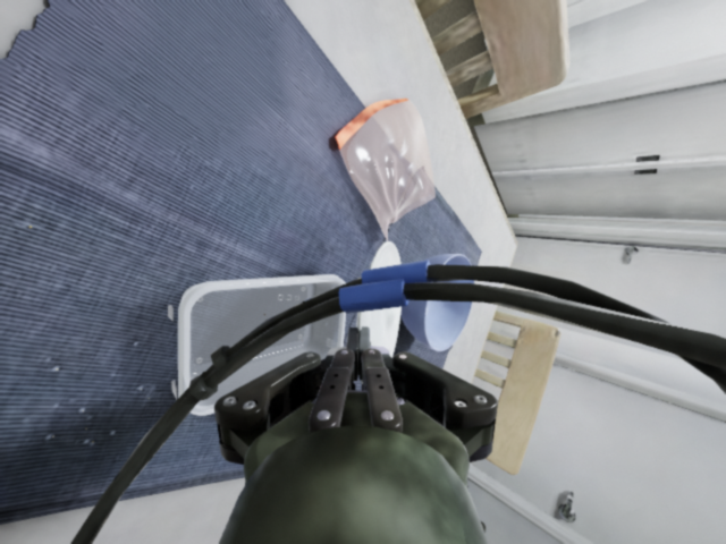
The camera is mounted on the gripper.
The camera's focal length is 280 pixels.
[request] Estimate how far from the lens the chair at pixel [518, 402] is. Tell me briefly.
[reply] It's 81.8 centimeters away.
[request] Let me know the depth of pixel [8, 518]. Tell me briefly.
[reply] 18.3 centimeters or so.
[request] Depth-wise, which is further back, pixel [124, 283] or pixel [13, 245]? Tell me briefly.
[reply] Pixel [124, 283].
